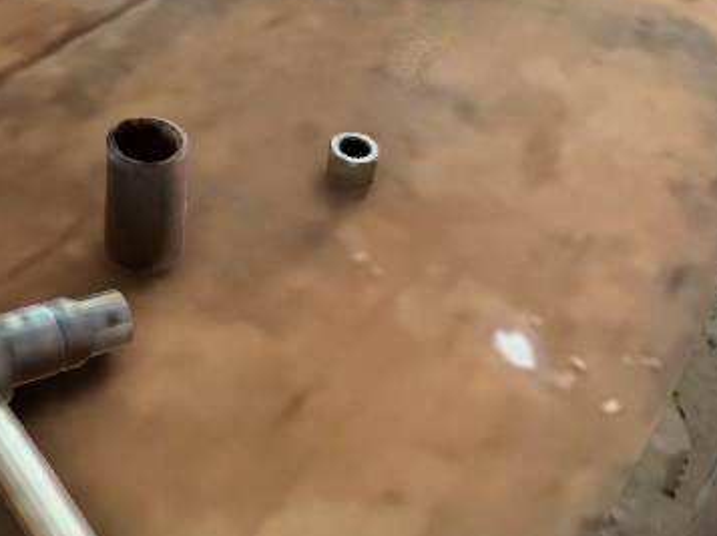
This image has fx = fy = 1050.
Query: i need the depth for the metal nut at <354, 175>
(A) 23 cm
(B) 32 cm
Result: (B)
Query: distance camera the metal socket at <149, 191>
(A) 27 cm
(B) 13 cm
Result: (A)
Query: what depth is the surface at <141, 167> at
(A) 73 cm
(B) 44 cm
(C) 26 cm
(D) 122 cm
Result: (C)
